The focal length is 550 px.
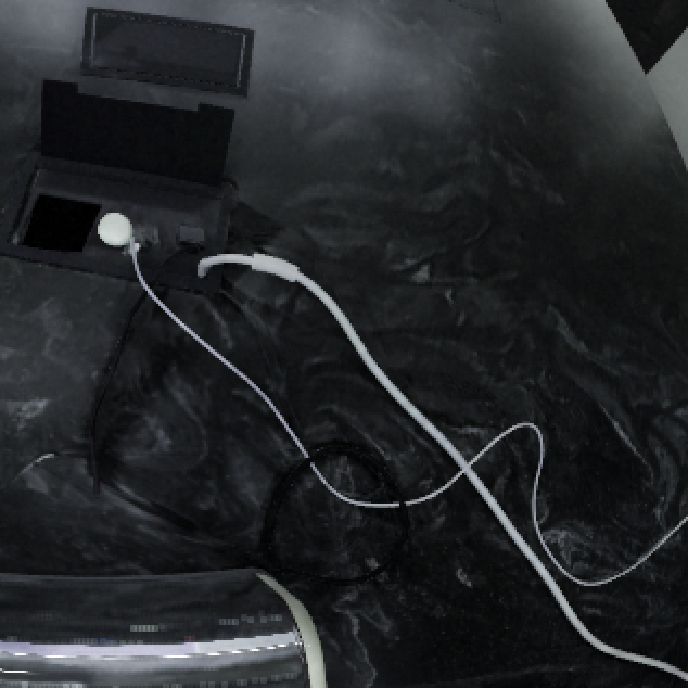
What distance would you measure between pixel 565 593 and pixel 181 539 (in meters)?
0.39

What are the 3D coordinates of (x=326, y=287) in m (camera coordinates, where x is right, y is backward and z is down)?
(-0.017, -0.534, -0.055)

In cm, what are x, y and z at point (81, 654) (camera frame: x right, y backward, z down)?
(-12.8, -23.9, 17.4)

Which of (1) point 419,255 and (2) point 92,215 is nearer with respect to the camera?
(2) point 92,215

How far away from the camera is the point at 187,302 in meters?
0.48

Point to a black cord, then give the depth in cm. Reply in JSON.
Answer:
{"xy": [276, 508], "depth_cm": 44.4}

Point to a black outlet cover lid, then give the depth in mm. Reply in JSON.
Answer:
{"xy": [92, 124], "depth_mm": 461}

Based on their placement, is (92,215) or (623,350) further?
(623,350)

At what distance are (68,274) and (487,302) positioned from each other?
0.43 meters

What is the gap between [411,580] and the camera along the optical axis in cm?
47.1

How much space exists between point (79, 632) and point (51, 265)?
0.34 meters

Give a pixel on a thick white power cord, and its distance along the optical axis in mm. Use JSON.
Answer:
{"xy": [289, 272], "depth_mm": 486}

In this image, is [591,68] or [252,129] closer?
[252,129]

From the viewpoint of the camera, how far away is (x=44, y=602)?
28.5 cm

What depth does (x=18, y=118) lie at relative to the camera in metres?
0.48

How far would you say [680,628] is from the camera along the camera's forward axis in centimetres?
54.5

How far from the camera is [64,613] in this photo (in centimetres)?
26.9

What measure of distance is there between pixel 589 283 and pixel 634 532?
0.31 metres

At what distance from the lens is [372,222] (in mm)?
576

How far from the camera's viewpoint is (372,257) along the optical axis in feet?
1.84
